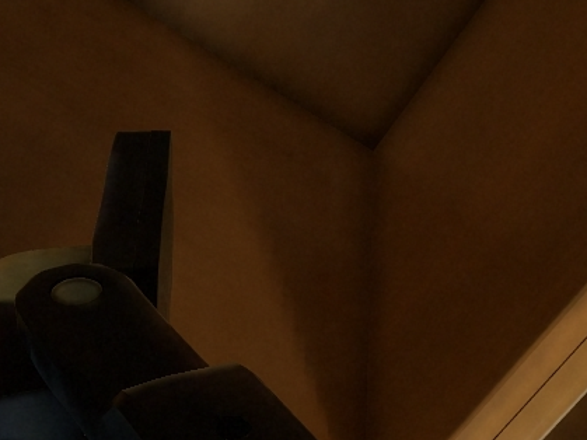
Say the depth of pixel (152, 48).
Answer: 31.6 cm
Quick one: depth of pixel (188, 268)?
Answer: 25.6 cm
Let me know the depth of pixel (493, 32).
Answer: 30.2 cm
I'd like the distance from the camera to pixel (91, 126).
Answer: 27.4 cm
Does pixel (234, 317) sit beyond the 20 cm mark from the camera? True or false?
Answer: True
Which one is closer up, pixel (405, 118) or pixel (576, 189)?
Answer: Pixel (576, 189)
